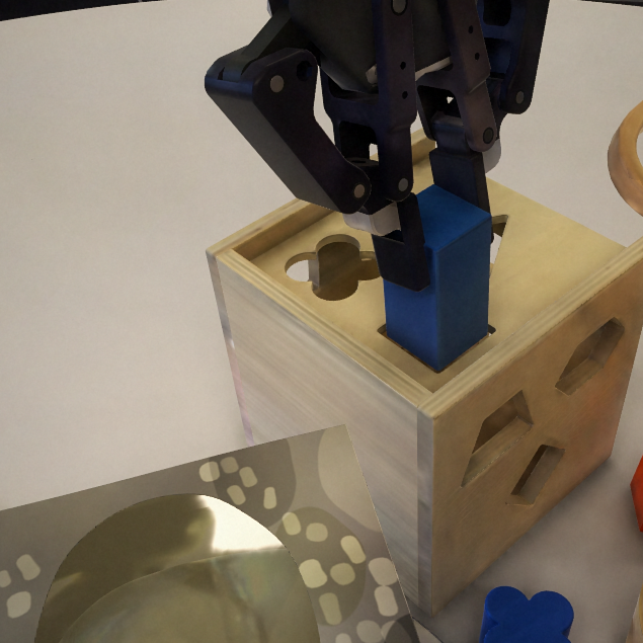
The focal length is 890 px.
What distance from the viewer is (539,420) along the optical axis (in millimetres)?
377

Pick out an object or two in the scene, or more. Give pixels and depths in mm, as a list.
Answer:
- blue block (466, 239): 316 mm

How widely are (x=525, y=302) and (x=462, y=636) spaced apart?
0.507 ft

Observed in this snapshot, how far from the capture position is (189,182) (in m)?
0.687

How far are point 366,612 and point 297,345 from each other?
6.70 inches

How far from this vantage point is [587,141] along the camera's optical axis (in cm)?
69.0

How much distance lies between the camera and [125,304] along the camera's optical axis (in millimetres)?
587

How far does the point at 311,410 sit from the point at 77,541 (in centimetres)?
16.9

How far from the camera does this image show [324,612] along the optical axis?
0.211m

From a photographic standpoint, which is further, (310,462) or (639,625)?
(639,625)

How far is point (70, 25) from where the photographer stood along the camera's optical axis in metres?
0.917

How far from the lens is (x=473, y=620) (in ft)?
1.333

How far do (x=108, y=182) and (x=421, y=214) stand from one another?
429mm

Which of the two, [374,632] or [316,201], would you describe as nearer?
[374,632]

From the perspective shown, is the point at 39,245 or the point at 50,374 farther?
the point at 39,245

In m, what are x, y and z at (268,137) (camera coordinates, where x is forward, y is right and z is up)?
(0.264, -0.016, 0.055)

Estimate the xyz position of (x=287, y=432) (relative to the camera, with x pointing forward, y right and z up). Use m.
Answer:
(0.429, -0.017, -0.054)

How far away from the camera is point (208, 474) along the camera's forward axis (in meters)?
0.247
